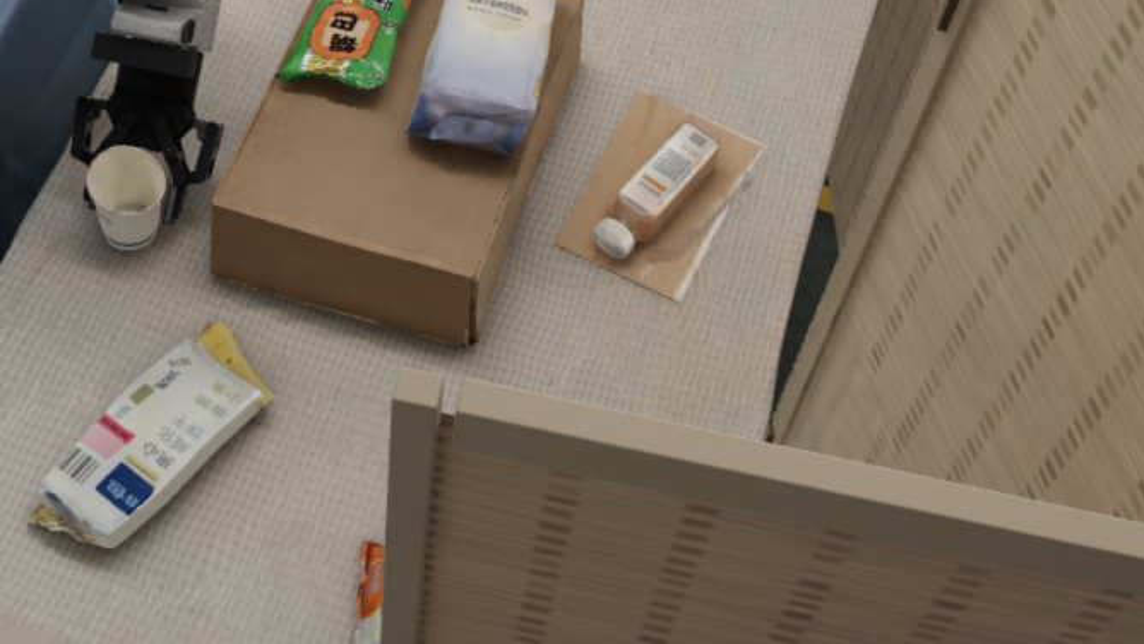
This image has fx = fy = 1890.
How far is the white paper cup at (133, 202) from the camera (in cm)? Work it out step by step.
Physical size: about 10.1 cm
Edge pixels: (112, 147), (149, 242)
Size in pixels = sqrt((149 - 112)^2 + (242 - 147)^2) = 102 px
Depth = focal length * physical size / size in pixels = 1890 * 10.1 / 102 = 187.1 cm
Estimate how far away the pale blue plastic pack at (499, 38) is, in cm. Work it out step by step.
Physical size: about 10.5 cm
Edge pixels: (438, 20), (547, 52)
Size in pixels = sqrt((547 - 438)^2 + (52 - 20)^2) = 114 px
Depth = focal length * physical size / size in pixels = 1890 * 10.5 / 114 = 174.1 cm
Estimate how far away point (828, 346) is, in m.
1.494
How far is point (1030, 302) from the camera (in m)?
1.155
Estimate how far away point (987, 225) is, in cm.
118.8
